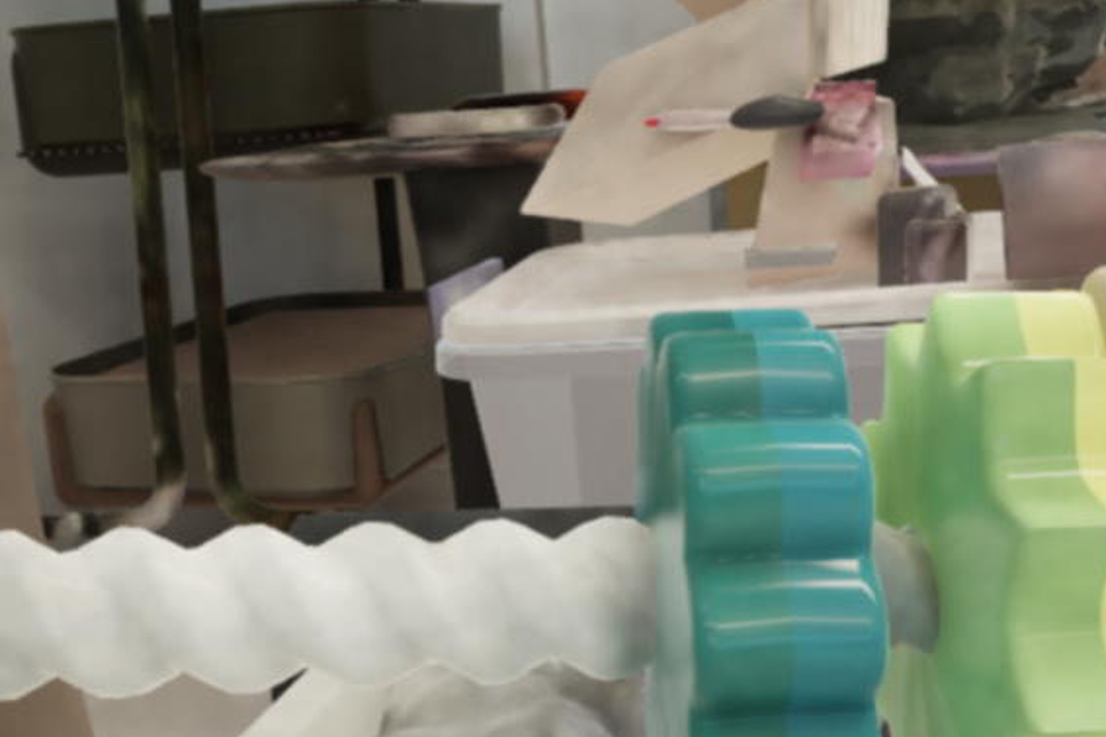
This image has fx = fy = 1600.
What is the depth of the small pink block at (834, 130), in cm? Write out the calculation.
Physical size ~ 3.8 cm
Endpoints: (801, 132), (879, 128)
Size in pixels = sqrt((879 - 801)**2 + (132 - 128)**2) = 78 px
Distance = focal length * physical size / size in pixels = 1600 * 3.8 / 78 = 77.9 cm
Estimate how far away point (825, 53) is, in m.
0.803
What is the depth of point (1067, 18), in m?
1.159
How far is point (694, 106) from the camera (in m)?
0.814
